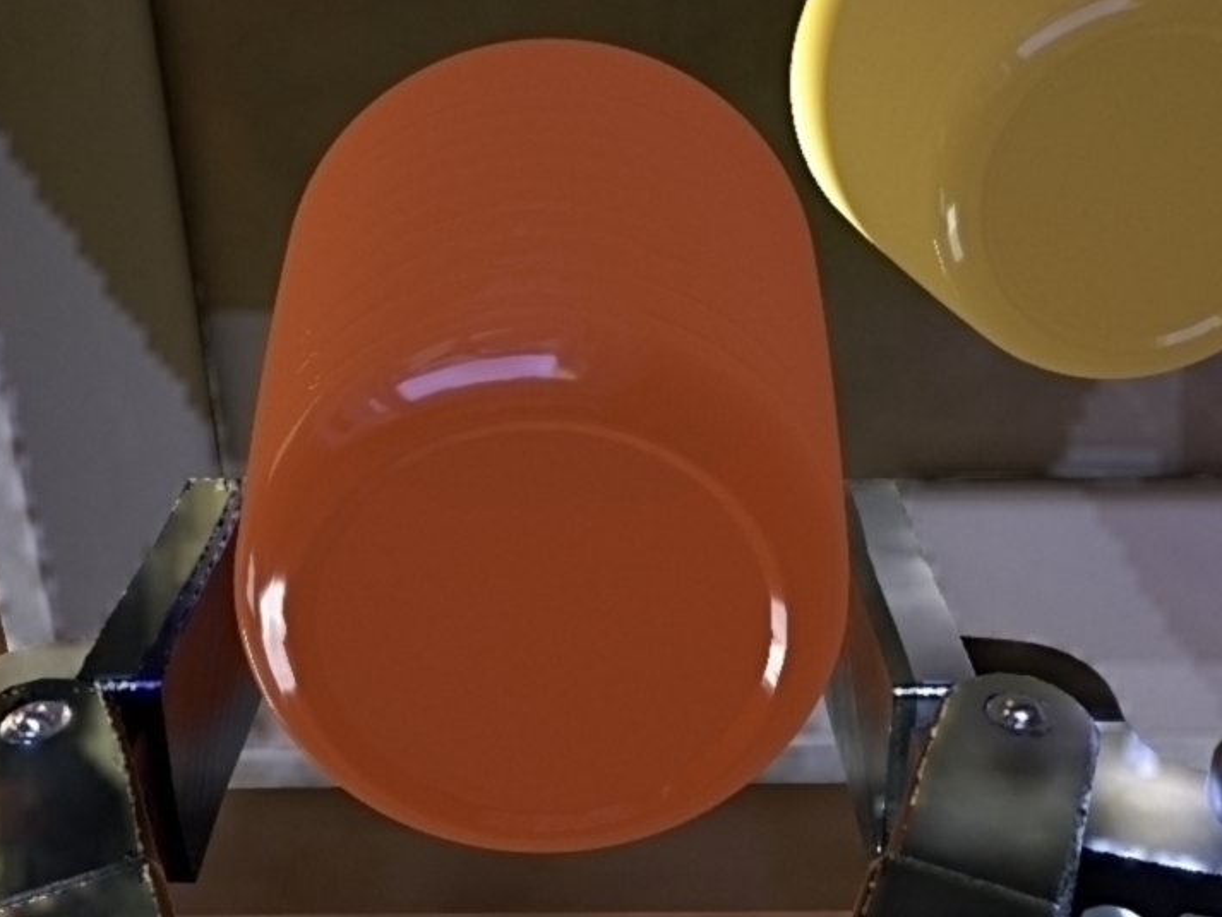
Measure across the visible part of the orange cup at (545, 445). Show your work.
True span ≈ 5.4 cm
Opposite edges: (250, 445), (839, 445)
Apparent span = 839 − 250 = 589 px
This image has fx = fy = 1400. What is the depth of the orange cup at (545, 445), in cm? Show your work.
Depth = focal length × true span ÷ apparent span = 1400 × 5.4 ÷ 589 = 12.8 cm
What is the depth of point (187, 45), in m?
0.262
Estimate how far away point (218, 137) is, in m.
0.269
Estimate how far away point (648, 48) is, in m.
0.261
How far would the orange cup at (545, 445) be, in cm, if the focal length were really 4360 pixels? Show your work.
Depth = focal length × true span ÷ apparent span = 4360 × 5.4 ÷ 589 = 40.0 cm
